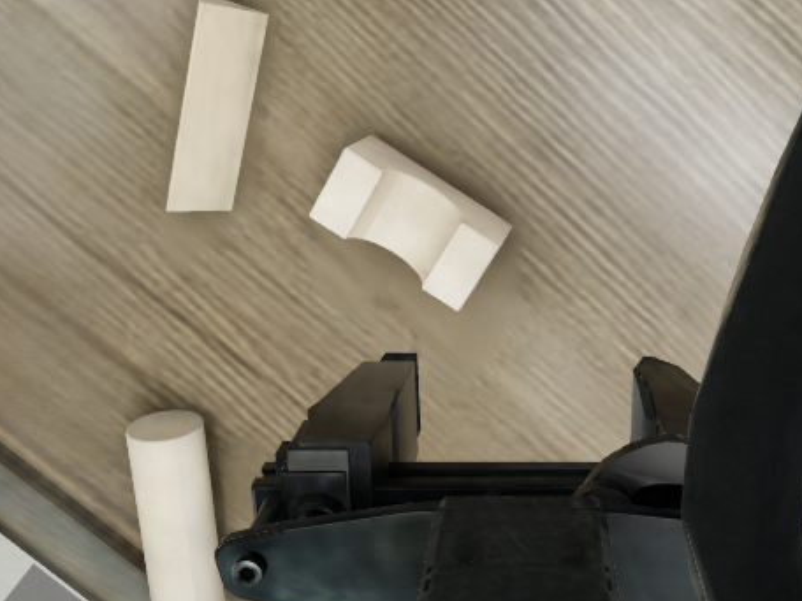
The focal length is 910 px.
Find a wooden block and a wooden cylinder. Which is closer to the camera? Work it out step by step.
Wooden block: at (447, 220), depth ~ 31.6 cm
Wooden cylinder: at (190, 517), depth ~ 36.7 cm
Depths: 31.6 < 36.7
Closer to the camera: wooden block
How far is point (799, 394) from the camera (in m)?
0.046
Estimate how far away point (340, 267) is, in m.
0.349
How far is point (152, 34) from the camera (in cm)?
32.9
